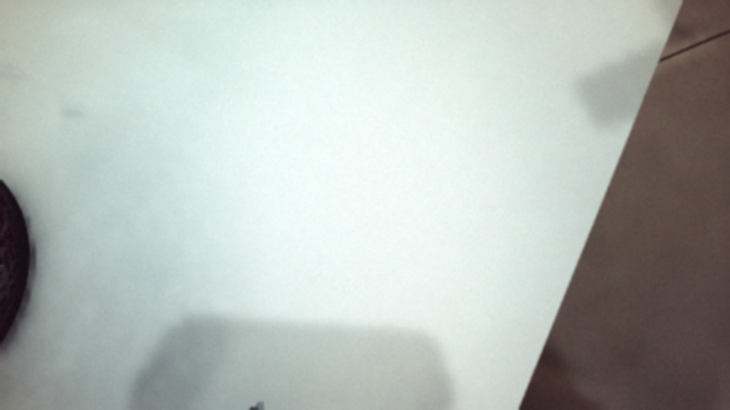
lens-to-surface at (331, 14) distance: 7.5 inches
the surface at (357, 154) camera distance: 6.9 inches
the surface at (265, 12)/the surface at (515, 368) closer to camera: the surface at (515, 368)
